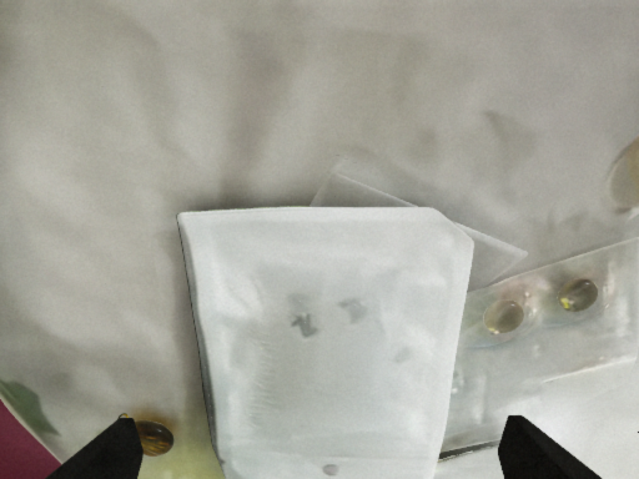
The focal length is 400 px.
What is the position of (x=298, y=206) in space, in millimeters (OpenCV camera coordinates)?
(-5, -8, 100)

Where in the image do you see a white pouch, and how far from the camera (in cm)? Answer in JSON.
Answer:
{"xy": [346, 324], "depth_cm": 11.1}

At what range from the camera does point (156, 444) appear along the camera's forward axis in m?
0.135

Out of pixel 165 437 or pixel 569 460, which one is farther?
pixel 165 437

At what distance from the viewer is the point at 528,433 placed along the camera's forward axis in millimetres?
83

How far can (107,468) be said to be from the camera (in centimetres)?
8.3

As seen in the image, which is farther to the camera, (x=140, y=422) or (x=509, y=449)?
(x=140, y=422)

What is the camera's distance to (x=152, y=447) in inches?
5.33

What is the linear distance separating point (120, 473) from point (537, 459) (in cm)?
8.9

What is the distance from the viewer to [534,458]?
0.265ft

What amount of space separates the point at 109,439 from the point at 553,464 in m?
0.090

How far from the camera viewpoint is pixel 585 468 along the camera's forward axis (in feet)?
0.237

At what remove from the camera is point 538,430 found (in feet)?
0.276

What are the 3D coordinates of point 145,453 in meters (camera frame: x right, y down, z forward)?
(-0.060, 0.074, 0.137)

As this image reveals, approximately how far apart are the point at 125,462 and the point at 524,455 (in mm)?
89

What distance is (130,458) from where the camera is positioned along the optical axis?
0.093 meters
